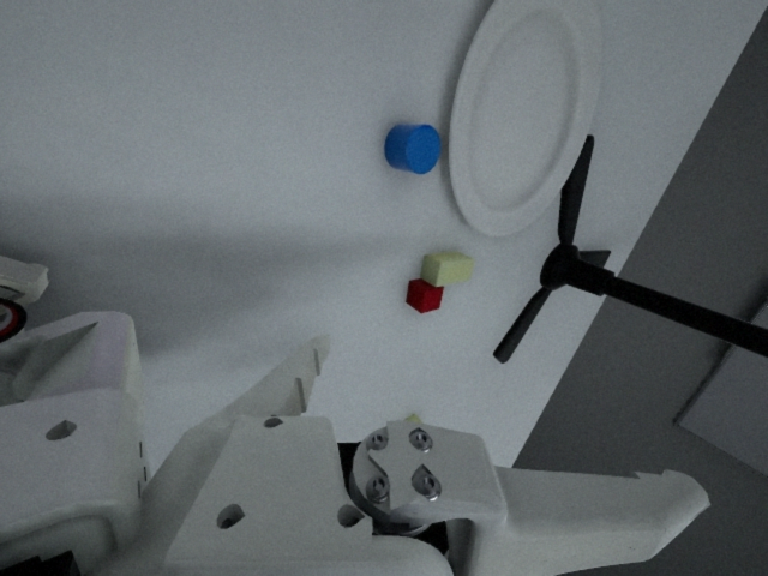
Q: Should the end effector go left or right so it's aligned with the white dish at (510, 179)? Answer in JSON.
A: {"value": "right"}
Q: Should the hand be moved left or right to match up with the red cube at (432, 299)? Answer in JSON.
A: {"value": "right"}
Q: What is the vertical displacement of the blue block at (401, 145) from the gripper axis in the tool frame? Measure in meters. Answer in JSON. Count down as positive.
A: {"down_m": -0.088}
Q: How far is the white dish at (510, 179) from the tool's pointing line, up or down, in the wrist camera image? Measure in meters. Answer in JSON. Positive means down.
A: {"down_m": -0.065}
